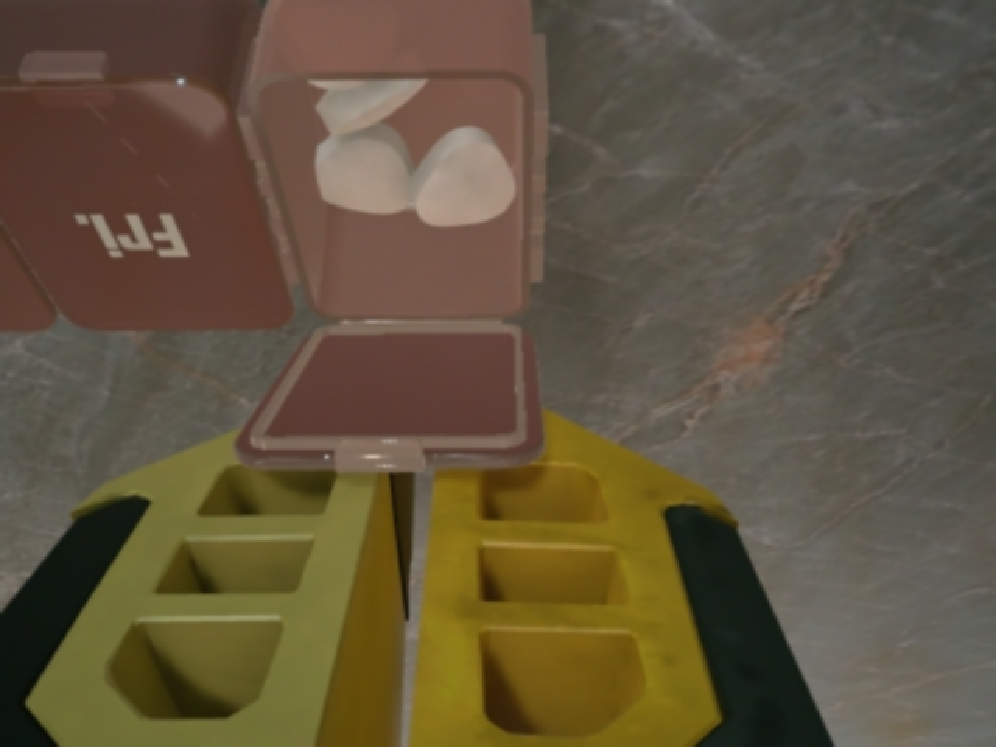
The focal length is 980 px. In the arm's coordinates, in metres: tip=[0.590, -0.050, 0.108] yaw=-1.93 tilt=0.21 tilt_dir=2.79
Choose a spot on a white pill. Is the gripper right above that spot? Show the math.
White pill: pixel (352, 173)
Where the gripper would land: (435, 197)
Offset right in the image ≈ -0.009 m
Offset up in the image ≈ 0.013 m
Image right, in the arm's axes = (cos(yaw), sin(yaw)) = (cos(-1.93), sin(-1.93)) = (-0.352, -0.936)
Image up, in the arm's axes = (-sin(yaw), cos(yaw)) = (0.936, -0.352)
Move = offset right × image right + offset up × image up = -0.009 × (-0.352, -0.936) + 0.013 × (0.936, -0.352) = (0.015, 0.004) m
Goal = tip + move = (0.590, -0.050) + (0.015, 0.004) = (0.605, -0.046) m
Length of the move = √(0.015² + 0.004²) = 0.016 m
Lined up (within 0.02 m)? 0.016 < 0.02, so yes
